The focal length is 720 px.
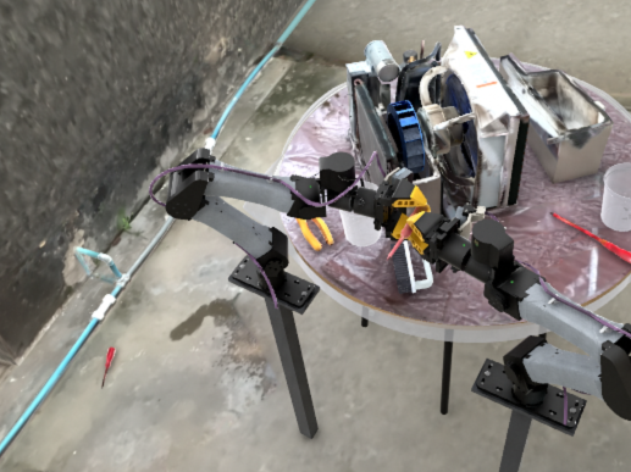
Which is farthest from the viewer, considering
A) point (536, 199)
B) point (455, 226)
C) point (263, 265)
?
point (536, 199)

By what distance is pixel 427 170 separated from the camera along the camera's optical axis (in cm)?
172.5

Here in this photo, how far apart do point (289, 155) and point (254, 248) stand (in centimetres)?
49.9

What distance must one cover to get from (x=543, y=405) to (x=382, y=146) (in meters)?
0.65

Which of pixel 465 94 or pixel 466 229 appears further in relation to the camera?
pixel 465 94

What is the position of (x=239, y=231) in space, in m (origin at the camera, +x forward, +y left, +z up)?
(1.528, 0.160, 0.010)

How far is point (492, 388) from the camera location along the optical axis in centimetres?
145.8

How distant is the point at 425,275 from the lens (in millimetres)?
1680

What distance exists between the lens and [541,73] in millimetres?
1885

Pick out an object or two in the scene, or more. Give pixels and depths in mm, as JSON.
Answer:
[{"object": "open rectangular container", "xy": [569, 149], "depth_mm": 1739}, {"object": "scrub brush", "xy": [407, 276], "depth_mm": 1615}]

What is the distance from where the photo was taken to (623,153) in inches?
73.44

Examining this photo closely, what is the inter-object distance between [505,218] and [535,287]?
0.55 metres

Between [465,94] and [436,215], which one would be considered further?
[465,94]

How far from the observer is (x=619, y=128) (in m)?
1.93

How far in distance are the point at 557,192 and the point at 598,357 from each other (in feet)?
2.49

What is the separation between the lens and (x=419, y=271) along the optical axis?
168.8cm

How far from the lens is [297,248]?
1773mm

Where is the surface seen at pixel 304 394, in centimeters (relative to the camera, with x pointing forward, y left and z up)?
(208.7, 3.2, -45.7)
